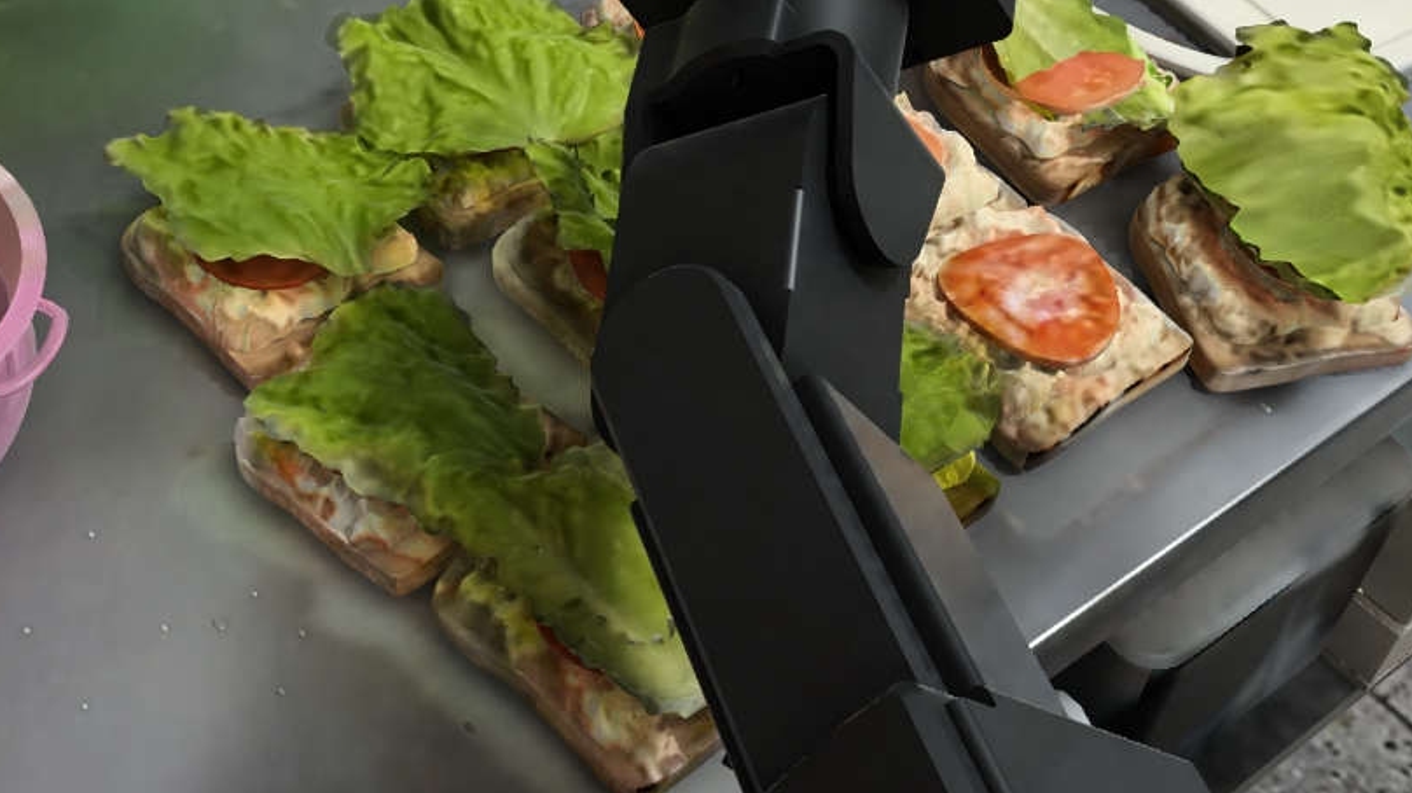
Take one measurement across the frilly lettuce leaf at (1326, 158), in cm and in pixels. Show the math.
Real size: about 8.4 cm
Endpoints: (1235, 235), (1408, 90)
Size in the image = sqrt((1408 - 1235)^2 + (235 - 90)^2) = 226 px
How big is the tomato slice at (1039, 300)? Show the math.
Real size: about 6.4 cm
Endpoints: (941, 300), (1118, 300)
Size in the image = 1118 - 941 = 177 px
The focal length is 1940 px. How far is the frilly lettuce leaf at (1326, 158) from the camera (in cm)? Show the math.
Distance from the camera = focal length * real size / size in the image = 1940 * 8.4 / 226 = 72.1 cm
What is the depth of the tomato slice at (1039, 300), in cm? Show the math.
Distance from the camera = focal length * real size / size in the image = 1940 * 6.4 / 177 = 70.1 cm
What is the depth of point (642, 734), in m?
0.587
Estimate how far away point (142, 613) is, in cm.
62.3
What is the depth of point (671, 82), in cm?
52.8
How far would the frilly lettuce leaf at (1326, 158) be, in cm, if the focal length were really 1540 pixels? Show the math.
Distance from the camera = focal length * real size / size in the image = 1540 * 8.4 / 226 = 57.2 cm
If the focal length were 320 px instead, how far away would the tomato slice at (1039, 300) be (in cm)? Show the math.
Distance from the camera = focal length * real size / size in the image = 320 * 6.4 / 177 = 11.6 cm
